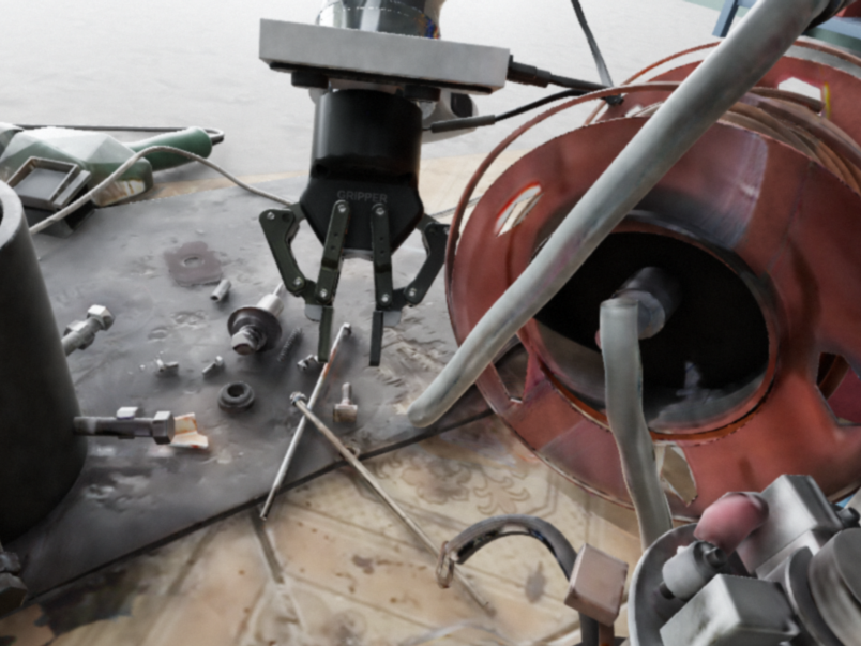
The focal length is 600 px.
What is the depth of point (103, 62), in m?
0.99
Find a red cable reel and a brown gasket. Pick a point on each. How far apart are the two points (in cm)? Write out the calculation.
Red cable reel: pixel (713, 209), depth: about 25.3 cm
Brown gasket: pixel (183, 274), depth: about 52.0 cm
Offset in the image plane: about 31.7 cm
Depth offset = 52.0 - 25.3 = 26.7 cm
Total distance = sqrt(offset in the image plane^2 + depth offset^2) = sqrt(31.7^2 + 26.7^2) = 41.4 cm
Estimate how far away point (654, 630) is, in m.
0.14
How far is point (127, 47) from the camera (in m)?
1.07
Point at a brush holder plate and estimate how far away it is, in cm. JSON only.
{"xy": [710, 634], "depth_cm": 12.0}
